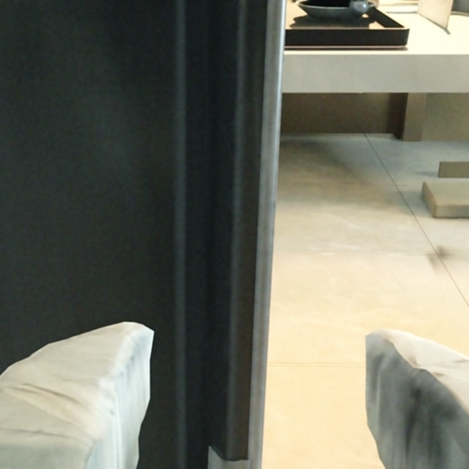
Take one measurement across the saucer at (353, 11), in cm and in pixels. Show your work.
Actual size ≈ 7.8 cm
Edges: (303, 10), (369, 10)
Size in the image = 369 − 303 = 66 px
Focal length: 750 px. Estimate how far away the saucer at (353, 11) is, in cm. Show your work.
Distance from the camera = focal length × actual size / size in the image = 750 × 7.8 / 66 = 88.6 cm
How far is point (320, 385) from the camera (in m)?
1.66
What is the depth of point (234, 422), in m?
0.14
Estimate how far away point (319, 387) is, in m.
1.66
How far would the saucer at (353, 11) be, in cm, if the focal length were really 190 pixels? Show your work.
Distance from the camera = focal length × actual size / size in the image = 190 × 7.8 / 66 = 22.5 cm
